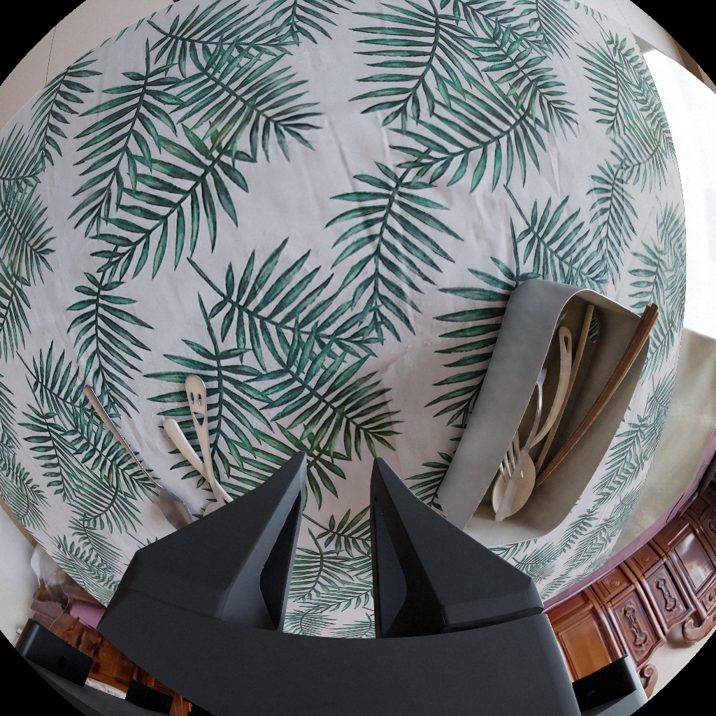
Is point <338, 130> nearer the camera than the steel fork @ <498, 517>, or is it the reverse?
Point <338, 130> is in front.
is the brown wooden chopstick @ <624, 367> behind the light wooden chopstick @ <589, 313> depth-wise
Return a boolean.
False
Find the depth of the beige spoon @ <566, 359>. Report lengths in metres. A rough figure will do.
Around 0.21 metres.
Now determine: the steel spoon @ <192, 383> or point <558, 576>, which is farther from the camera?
Point <558, 576> sits farther back.
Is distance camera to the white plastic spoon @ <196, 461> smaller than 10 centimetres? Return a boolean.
False
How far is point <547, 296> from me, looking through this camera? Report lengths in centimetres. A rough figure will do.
That's 16 centimetres.
